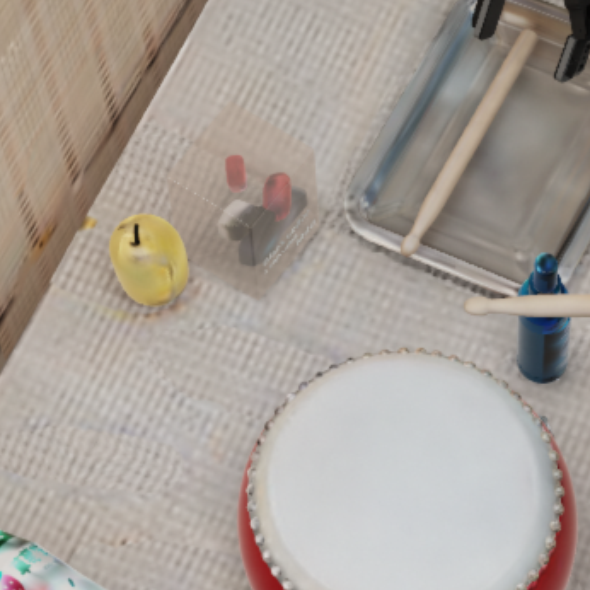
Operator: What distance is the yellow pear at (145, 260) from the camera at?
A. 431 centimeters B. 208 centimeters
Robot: B.
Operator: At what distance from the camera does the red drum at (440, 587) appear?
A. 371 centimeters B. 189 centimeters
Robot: B.
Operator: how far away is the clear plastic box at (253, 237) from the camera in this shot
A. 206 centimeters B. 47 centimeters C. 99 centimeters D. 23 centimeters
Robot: A.
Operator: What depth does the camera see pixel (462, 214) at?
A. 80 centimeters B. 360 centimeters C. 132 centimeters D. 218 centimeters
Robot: D.
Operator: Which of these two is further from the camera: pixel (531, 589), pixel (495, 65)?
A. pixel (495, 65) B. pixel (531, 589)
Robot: A.
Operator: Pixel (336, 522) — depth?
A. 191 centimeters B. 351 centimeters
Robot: A.
